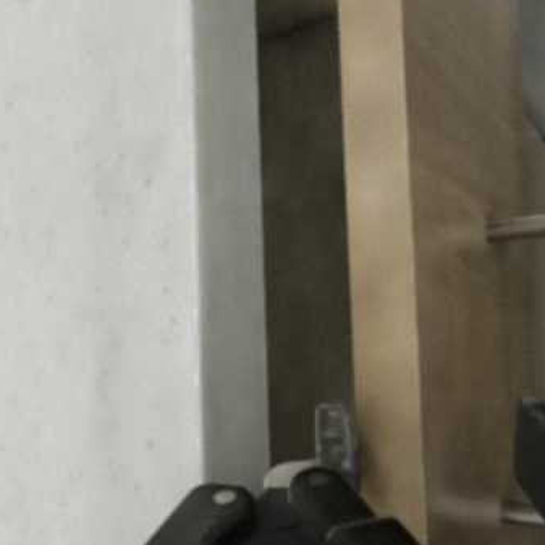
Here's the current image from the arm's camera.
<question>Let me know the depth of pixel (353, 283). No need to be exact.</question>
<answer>16 cm</answer>
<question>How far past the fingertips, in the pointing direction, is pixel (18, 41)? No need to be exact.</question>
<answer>5 cm</answer>
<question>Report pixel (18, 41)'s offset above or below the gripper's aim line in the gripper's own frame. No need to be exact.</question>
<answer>up: 11 cm</answer>
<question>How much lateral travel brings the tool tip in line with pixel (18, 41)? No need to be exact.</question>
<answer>left: 13 cm</answer>
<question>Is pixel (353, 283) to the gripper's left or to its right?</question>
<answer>left</answer>
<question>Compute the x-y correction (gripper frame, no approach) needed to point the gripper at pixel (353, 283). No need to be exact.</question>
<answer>left: 2 cm, up: 4 cm</answer>
